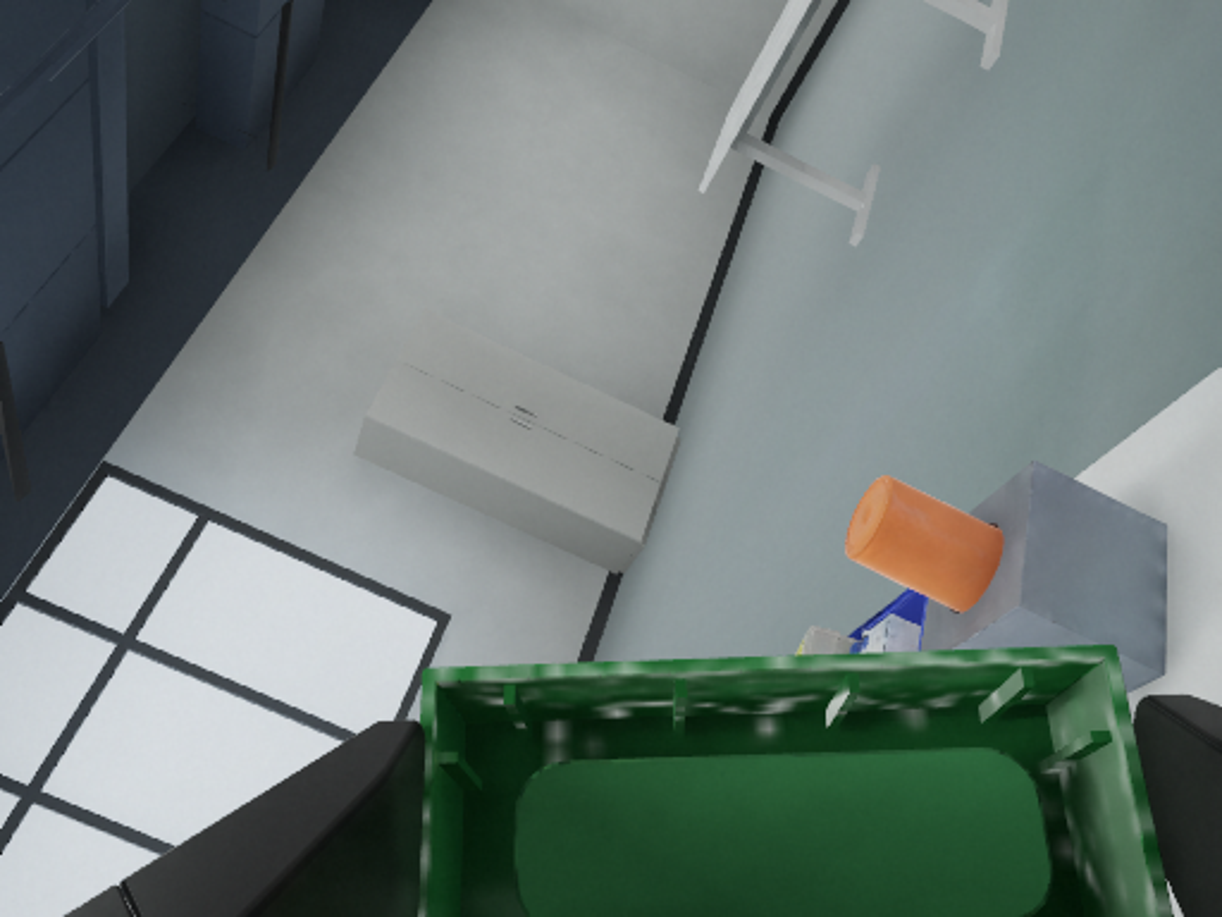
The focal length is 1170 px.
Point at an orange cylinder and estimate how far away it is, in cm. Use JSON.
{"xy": [903, 533], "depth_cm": 57.4}
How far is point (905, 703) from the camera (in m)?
0.12
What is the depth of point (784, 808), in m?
0.10
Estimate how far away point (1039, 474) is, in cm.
58.6
